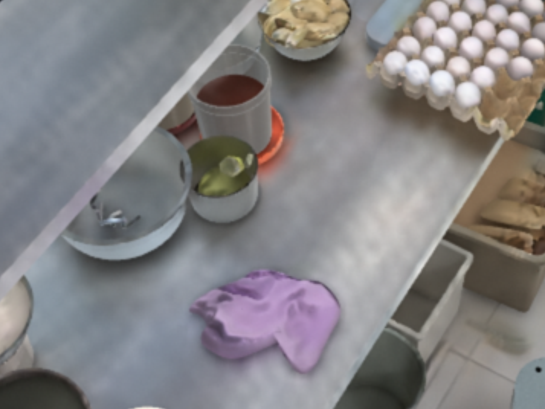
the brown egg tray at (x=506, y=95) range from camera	1.8 m.
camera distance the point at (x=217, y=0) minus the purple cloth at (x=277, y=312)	-0.2 m.
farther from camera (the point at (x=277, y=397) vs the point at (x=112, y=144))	The point at (x=277, y=397).
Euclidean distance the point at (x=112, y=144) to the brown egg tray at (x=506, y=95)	0.8 m.
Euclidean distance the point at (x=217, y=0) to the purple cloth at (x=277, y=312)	0.5 m.
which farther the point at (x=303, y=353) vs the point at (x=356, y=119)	The point at (x=356, y=119).
